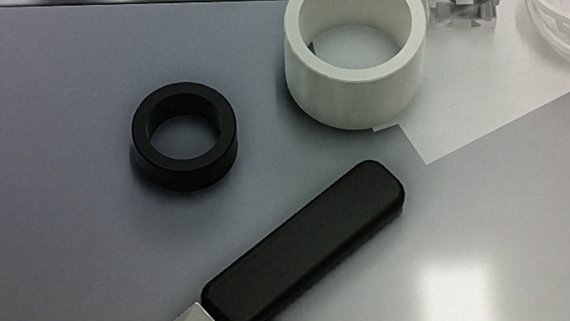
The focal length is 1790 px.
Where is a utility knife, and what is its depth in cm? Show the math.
Pixel: (365, 213)
Endpoints: (271, 232), (311, 282)
Span in the image = sqrt((311 - 271)^2 + (282 - 232)^2) = 64 px
Actual span ≈ 2.6 cm
Distance = focal length * actual span / span in the image = 1790 * 2.6 / 64 = 72.7 cm
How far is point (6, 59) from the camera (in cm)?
79.1
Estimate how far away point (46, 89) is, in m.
0.783
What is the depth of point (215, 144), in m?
0.747
